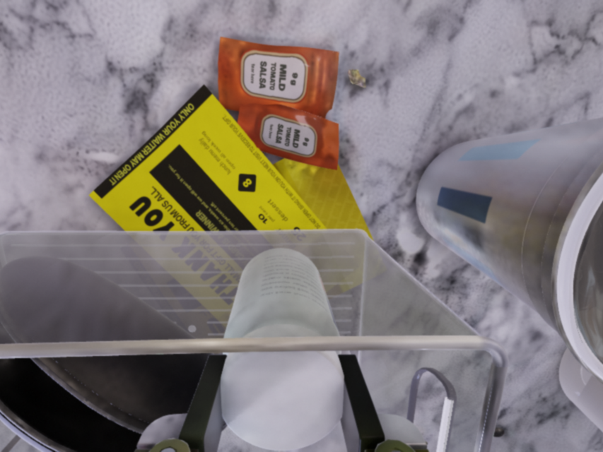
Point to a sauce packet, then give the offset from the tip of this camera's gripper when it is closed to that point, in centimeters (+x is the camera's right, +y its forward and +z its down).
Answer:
[280, 79], offset (-0.5, 5.3, -14.5)

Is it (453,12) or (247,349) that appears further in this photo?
(453,12)

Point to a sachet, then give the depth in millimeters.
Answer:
[290,134], 185 millimeters

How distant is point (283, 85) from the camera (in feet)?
0.588

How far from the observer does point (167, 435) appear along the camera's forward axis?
3.38 inches

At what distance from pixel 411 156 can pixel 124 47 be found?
0.186 metres

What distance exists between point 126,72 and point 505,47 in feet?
0.743

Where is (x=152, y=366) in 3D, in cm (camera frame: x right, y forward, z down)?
(-7.7, 15.3, 7.2)

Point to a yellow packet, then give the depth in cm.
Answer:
[197, 171], 19.1 cm

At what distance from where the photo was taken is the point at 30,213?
191mm

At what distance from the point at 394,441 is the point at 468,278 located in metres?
0.172

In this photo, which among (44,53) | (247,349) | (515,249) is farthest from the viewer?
(44,53)

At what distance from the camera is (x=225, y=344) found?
0.266ft

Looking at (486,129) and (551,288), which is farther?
(486,129)

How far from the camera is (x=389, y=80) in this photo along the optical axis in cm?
19.0

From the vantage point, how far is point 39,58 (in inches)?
6.72

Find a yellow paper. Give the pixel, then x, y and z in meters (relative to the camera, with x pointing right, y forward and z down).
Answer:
(335, 195), at (0.021, 0.202, -0.020)

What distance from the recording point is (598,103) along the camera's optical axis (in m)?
0.203

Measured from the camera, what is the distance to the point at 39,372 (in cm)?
18.3

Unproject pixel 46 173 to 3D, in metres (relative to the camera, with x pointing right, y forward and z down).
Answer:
(-0.164, 0.186, -0.034)
